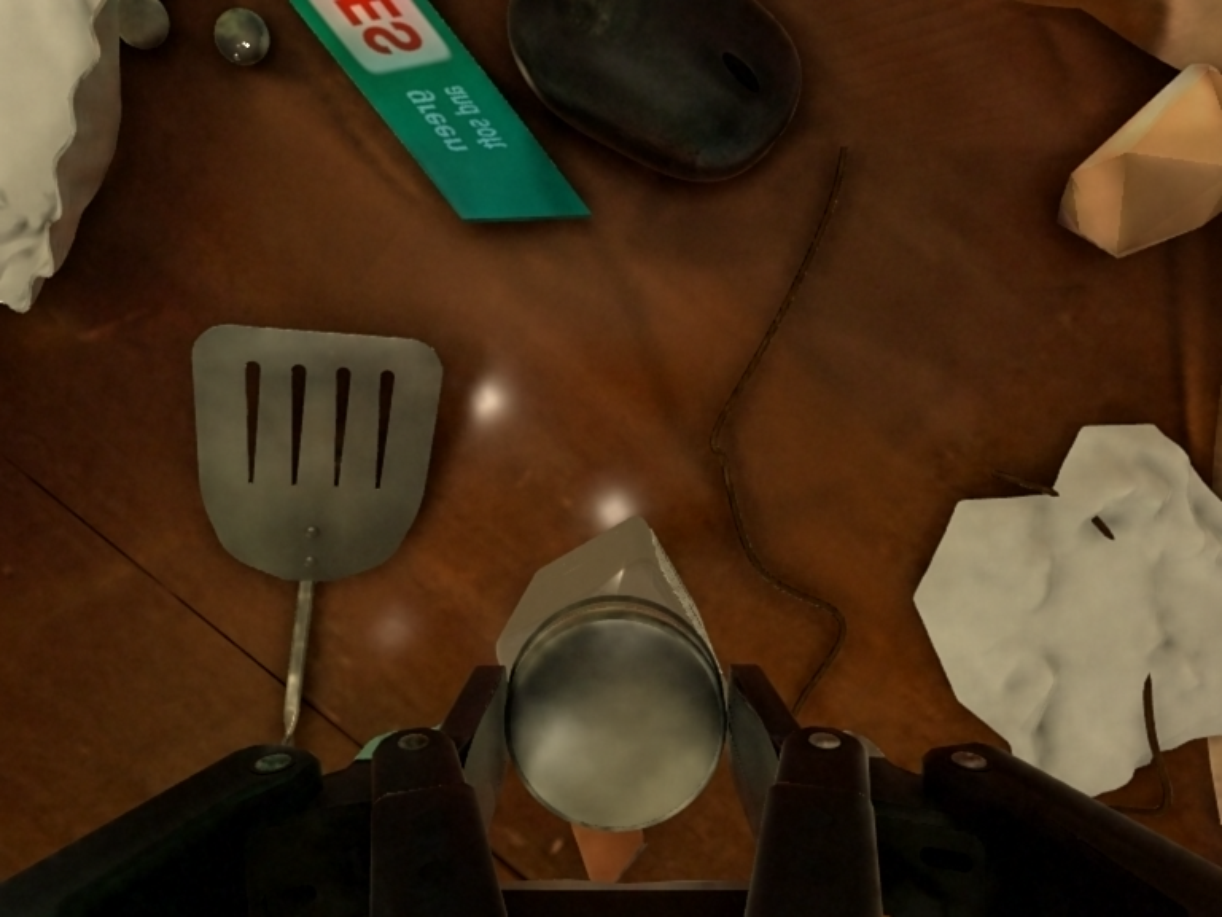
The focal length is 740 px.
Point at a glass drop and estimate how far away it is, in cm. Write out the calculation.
Pixel: (250, 35)
Edges: (215, 36), (268, 36)
Span in pixels = 268 − 215 = 53 px
Physical span ≈ 1.6 cm
Depth = focal length × physical span / span in pixels = 740 × 1.6 / 53 = 22.3 cm
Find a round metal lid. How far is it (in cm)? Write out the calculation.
Pixel: (653, 728)
Edges: (615, 595), (615, 830)
Span in pixels = 830 − 595 = 235 px
Physical span ≈ 4.4 cm
Depth = focal length × physical span / span in pixels = 740 × 4.4 / 235 = 13.9 cm
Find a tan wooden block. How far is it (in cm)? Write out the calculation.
Pixel: (1155, 164)
Edges: (1121, 129), (1207, 222)
Span in pixels = √((1207 − 1121)² + (222 − 129)²) = 127 px
Physical span ≈ 3.8 cm
Depth = focal length × physical span / span in pixels = 740 × 3.8 / 127 = 22.1 cm
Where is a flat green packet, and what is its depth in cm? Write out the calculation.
Pixel: (478, 120)
Edges: (401, 140), (485, 73)
Span in pixels = √((485 − 401)² + (140 − 73)²) = 107 px
Physical span ≈ 3.4 cm
Depth = focal length × physical span / span in pixels = 740 × 3.4 / 107 = 23.5 cm
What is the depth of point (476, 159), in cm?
23.4
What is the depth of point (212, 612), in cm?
25.5
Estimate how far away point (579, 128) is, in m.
0.238
